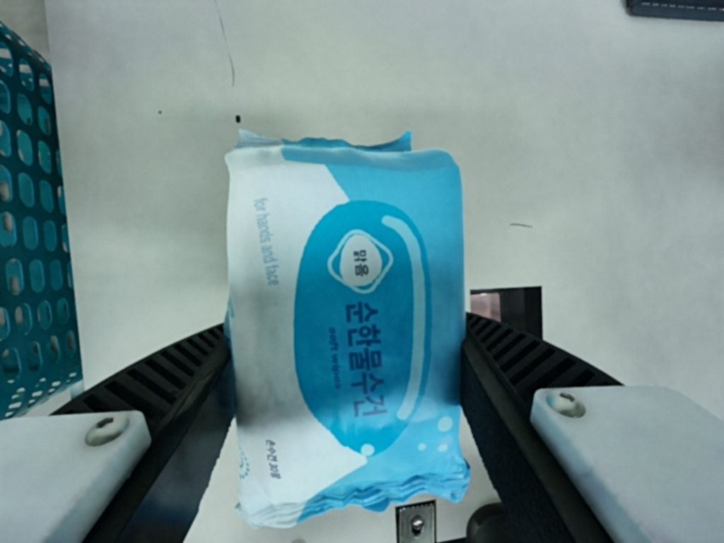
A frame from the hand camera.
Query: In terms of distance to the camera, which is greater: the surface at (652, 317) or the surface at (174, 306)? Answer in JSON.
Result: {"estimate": "surface at (652, 317)"}
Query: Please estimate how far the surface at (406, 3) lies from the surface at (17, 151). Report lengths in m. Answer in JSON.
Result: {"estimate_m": 0.33}
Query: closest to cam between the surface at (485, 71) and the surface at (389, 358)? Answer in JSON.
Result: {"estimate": "surface at (389, 358)"}
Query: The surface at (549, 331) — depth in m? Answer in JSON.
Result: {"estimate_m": 0.26}
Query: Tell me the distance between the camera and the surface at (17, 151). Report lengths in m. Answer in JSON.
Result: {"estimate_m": 0.21}
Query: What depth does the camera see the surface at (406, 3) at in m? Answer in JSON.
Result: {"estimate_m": 0.23}
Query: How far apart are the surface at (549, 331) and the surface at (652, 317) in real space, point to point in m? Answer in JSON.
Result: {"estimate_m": 0.11}
